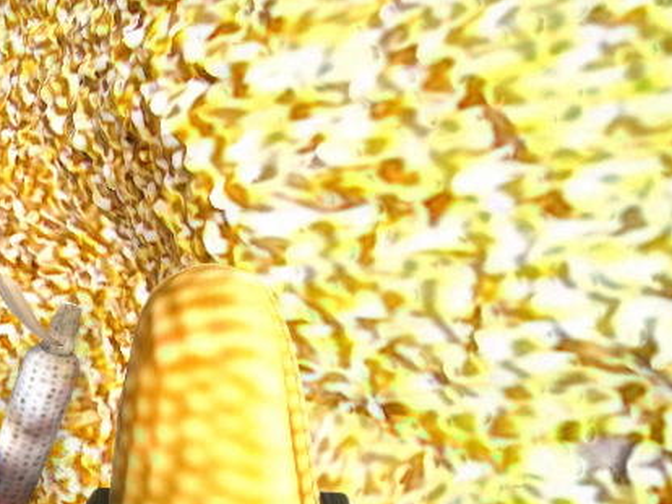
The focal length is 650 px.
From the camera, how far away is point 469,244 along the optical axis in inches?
11.27

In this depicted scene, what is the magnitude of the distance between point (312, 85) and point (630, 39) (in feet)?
0.419

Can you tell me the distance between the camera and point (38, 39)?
0.374 metres

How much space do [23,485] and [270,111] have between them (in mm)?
258

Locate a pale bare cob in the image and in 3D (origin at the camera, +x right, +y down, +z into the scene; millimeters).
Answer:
(23,452), at (-177, 114, 350)

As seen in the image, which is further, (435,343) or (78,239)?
(78,239)

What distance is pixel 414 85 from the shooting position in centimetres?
27.7

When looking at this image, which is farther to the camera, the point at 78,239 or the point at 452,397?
the point at 78,239

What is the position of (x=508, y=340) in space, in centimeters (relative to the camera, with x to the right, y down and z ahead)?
(7.4, 3.8, 28.7)

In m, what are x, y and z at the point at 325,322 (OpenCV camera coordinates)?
(-0.005, 0.032, 0.297)

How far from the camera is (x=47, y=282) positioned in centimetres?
39.3

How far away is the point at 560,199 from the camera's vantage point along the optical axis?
0.918 ft

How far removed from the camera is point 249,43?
0.280 meters

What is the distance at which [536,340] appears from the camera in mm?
288

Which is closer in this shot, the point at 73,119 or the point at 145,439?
the point at 145,439

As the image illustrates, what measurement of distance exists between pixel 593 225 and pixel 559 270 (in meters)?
0.023

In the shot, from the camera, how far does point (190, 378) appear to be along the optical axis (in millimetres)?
122

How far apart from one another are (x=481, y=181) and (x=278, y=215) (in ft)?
0.287
